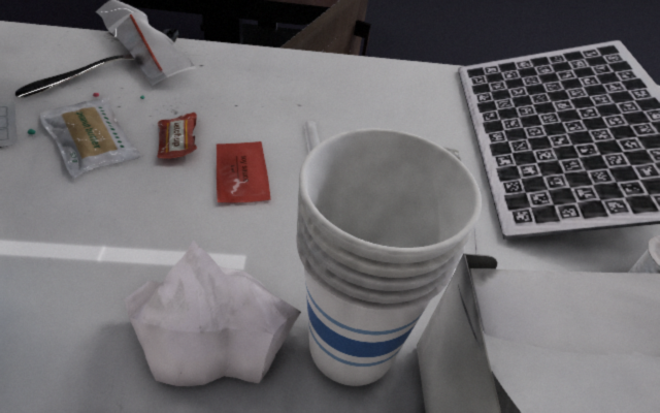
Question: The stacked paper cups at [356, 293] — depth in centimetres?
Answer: 22.0 cm.

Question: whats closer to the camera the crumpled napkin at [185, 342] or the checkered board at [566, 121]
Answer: The crumpled napkin.

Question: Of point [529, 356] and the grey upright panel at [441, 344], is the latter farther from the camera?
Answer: Yes.

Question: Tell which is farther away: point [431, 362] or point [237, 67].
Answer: Point [237, 67].

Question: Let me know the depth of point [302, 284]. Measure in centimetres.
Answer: 36.0 cm.

